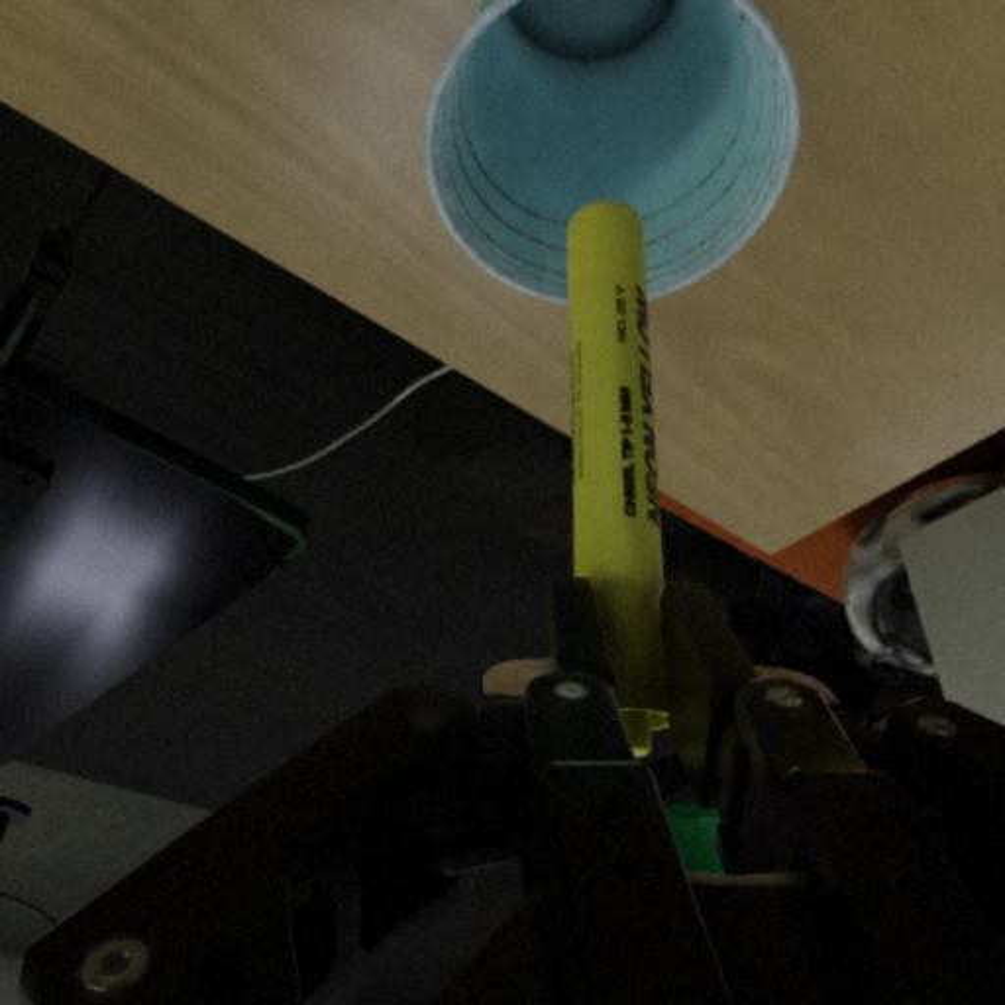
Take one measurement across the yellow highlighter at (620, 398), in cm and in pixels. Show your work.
True span ≈ 1.7 cm
Endpoints: (571, 400), (653, 398)
Apparent span = √((653 - 571)² + (400 - 398)²) = 82 px
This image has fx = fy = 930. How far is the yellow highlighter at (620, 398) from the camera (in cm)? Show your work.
Distance = focal length × true span / apparent span = 930 × 1.7 / 82 = 19.3 cm
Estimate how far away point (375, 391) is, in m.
1.543
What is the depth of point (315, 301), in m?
1.396
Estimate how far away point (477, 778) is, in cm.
11.6
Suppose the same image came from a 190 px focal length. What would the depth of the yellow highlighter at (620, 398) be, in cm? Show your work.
Distance = focal length × true span / apparent span = 190 × 1.7 / 82 = 3.9 cm
